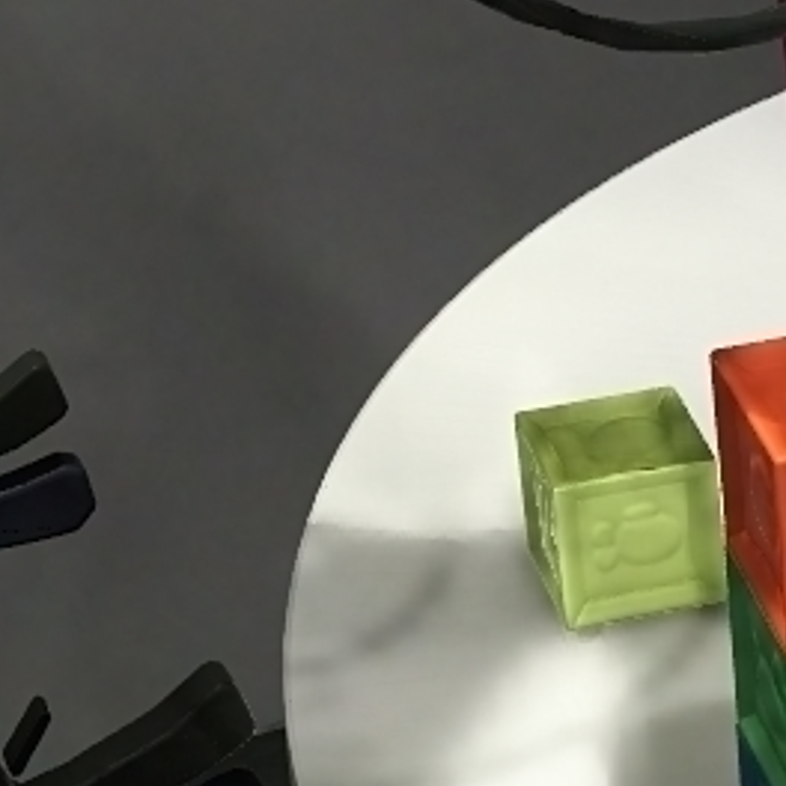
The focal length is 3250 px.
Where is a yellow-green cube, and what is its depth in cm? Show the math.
Pixel: (599, 477)
Endpoints: (603, 396), (641, 615)
Size in pixels = sqrt((641 - 603)**2 + (615 - 396)**2) = 222 px
True size ~ 7.5 cm
Depth = focal length * true size / size in pixels = 3250 * 7.5 / 222 = 109.8 cm
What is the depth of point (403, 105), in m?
2.132
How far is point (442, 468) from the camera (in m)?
1.144
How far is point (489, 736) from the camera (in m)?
0.996
